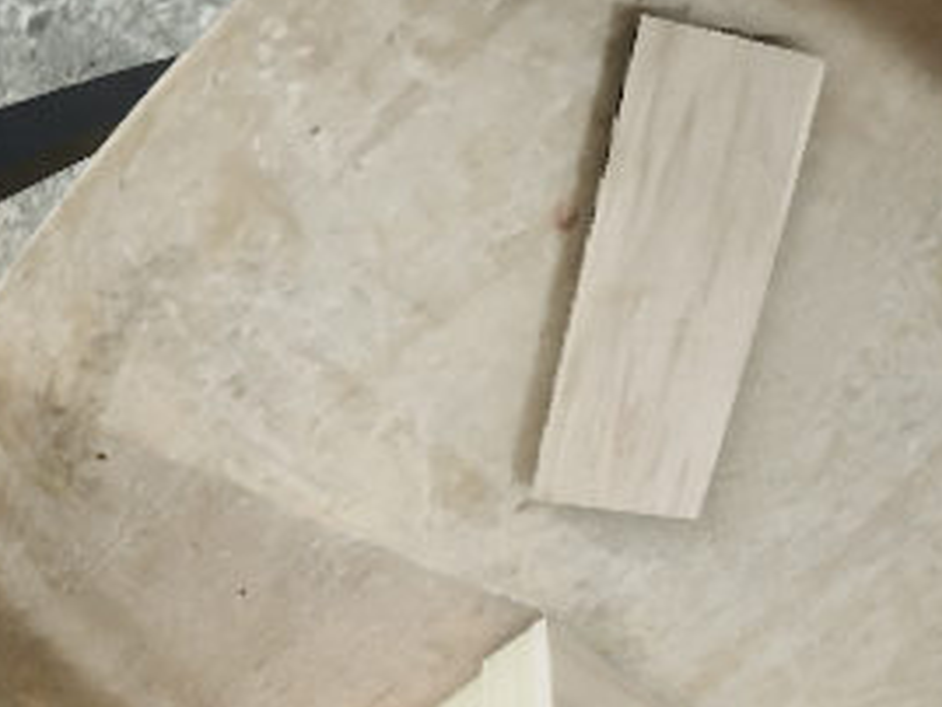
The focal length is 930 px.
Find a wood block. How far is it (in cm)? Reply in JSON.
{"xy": [695, 99], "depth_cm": 25.8}
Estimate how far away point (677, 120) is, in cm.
26.0
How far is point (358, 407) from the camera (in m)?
0.296
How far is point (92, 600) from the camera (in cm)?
31.9
